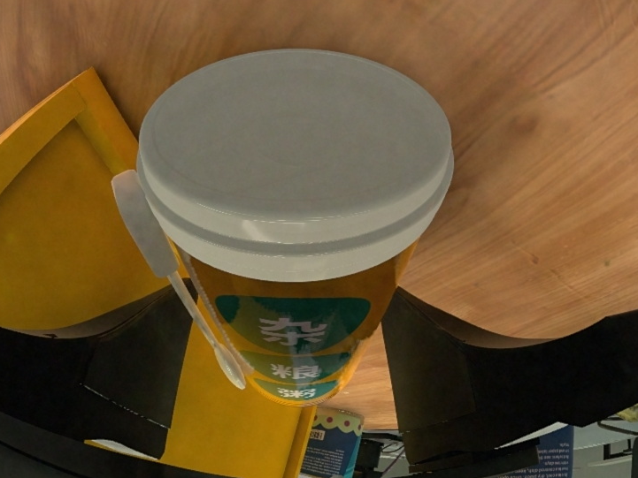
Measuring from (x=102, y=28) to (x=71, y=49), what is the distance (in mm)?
23

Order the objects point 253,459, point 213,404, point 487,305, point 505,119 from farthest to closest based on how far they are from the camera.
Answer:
point 253,459 → point 213,404 → point 487,305 → point 505,119

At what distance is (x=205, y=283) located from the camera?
67 millimetres

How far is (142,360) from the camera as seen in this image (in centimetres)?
9.2

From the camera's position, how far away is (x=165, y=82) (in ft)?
0.34

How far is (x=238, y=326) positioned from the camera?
7.8 centimetres

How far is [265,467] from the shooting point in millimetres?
247

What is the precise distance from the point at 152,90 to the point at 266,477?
303mm

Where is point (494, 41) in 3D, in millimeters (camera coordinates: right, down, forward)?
(46, -52, 70)

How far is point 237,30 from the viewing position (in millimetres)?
85

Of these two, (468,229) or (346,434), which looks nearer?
(468,229)

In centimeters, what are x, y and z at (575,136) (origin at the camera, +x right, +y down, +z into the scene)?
(8.0, -3.2, 8.1)

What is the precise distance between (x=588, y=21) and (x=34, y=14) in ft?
0.63

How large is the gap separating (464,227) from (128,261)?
14.5 centimetres

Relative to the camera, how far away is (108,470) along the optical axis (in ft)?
0.07

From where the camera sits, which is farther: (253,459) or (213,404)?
(253,459)

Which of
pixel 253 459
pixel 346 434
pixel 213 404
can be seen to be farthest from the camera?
pixel 346 434

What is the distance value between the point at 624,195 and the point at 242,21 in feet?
0.47

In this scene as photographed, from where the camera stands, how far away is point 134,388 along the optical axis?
0.277ft

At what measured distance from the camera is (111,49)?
9.4cm

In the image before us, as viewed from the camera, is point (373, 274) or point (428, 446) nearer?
point (373, 274)

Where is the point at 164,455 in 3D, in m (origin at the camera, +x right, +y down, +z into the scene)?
(-0.084, 0.118, 0.144)

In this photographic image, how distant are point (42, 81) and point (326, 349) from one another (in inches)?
6.67
